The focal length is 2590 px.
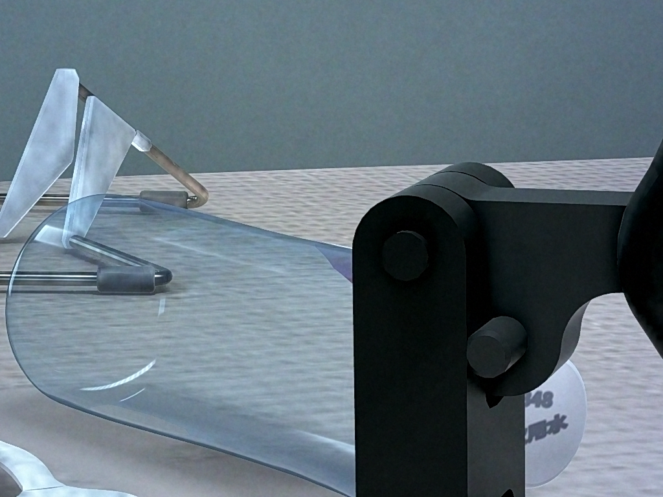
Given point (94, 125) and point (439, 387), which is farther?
point (94, 125)

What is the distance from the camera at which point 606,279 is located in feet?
0.865

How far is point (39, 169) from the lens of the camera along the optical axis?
932 mm

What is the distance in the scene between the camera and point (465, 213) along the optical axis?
10.38 inches

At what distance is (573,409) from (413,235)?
318mm

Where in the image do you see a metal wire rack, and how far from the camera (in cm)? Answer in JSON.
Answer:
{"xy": [42, 148], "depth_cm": 93.1}

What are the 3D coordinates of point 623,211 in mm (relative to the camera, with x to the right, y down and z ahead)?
(30, -4, 262)

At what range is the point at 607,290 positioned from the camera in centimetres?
26.4

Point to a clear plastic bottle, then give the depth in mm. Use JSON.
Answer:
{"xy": [282, 378], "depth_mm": 589}

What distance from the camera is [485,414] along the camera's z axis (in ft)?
0.885

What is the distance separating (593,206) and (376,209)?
0.072ft

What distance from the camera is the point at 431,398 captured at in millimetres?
264

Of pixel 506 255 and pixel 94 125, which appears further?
pixel 94 125

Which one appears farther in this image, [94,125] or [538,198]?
[94,125]

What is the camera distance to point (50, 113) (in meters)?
0.929

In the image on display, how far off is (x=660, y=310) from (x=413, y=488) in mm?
32

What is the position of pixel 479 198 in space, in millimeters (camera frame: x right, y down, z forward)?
(15, -5, 268)

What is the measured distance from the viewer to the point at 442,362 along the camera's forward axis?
263mm

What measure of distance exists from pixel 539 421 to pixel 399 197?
1.019ft
